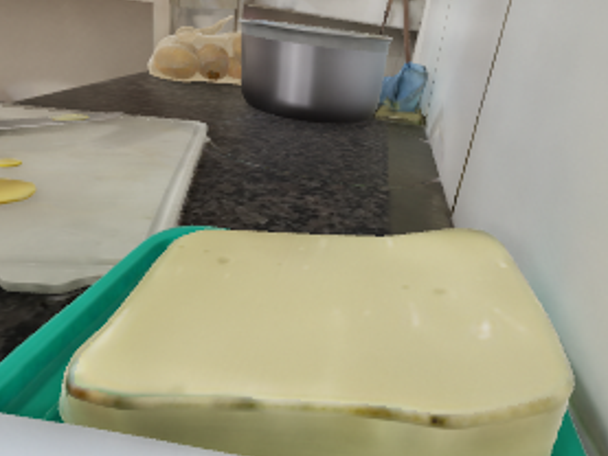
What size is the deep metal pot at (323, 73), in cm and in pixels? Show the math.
Physical size ≈ 22.2 cm
Edge pixels: (241, 65), (381, 82)
Size in pixels = √((381 − 241)² + (82 − 65)²) = 141 px
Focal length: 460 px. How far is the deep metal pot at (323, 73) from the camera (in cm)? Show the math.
Depth = focal length × physical size ÷ size in pixels = 460 × 22.2 ÷ 141 = 72.4 cm
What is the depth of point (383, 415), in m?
0.115
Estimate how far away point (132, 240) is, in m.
0.308
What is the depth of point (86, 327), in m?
0.173
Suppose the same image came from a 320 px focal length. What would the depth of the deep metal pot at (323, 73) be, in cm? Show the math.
Depth = focal length × physical size ÷ size in pixels = 320 × 22.2 ÷ 141 = 50.4 cm
